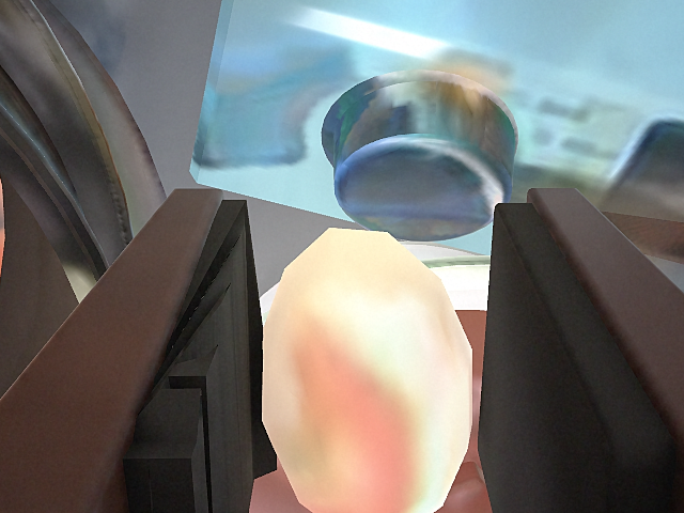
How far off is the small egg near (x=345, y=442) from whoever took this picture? 7.1 cm
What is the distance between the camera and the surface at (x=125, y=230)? 16.4 cm
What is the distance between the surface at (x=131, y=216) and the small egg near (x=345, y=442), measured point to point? 11.4 cm
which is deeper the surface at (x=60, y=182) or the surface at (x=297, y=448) the surface at (x=60, y=182)
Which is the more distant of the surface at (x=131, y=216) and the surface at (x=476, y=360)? the surface at (x=476, y=360)
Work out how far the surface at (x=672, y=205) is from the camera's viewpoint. 20.9 cm
